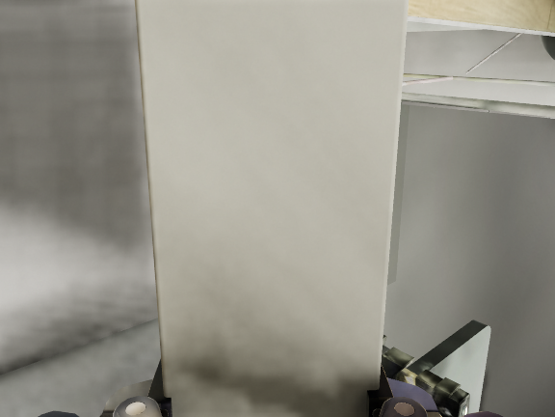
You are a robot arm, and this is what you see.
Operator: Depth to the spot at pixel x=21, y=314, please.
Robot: 0.365 m.
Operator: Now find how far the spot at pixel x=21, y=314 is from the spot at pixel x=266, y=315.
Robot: 0.302 m.
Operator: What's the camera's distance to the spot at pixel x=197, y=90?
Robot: 0.115 m.
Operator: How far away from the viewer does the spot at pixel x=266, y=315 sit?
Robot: 0.134 m.
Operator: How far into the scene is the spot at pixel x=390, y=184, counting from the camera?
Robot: 0.125 m.
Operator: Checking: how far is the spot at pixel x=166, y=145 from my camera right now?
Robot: 0.119 m.
